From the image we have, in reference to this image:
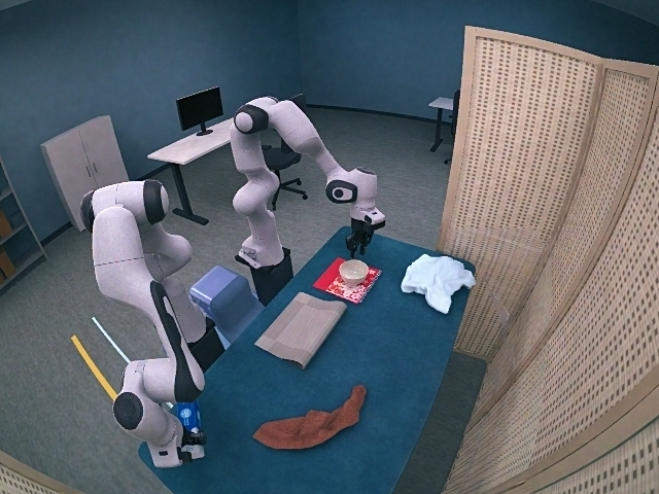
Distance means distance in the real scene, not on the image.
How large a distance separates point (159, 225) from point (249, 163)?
0.443 metres

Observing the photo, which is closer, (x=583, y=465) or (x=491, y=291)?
(x=583, y=465)

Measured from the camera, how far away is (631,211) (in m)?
0.445

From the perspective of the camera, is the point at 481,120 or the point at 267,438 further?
the point at 481,120

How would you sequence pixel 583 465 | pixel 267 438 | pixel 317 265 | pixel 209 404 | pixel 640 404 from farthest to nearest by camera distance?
pixel 317 265 > pixel 209 404 > pixel 267 438 > pixel 583 465 > pixel 640 404

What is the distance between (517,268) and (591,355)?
35.11 inches

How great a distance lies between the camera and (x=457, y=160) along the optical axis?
115.4cm

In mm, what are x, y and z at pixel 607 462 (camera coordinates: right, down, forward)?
(406, 316, 254)

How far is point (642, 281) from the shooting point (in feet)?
1.146

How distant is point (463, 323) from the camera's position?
1.620 meters

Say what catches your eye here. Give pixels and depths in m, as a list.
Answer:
- reddish-brown cloth [284,436]: 0.785 m
- woven placemat [299,319]: 1.149 m
- cream bowl [350,274]: 1.317 m
- white cloth [440,286]: 1.201 m

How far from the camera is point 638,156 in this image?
423 millimetres

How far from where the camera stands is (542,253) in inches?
46.35

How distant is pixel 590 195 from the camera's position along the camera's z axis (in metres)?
0.745

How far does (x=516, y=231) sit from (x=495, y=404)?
0.740 metres

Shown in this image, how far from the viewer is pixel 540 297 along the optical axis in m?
1.073

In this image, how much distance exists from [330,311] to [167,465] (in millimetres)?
765

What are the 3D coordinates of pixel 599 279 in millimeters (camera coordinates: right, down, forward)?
(631, 76, 546)
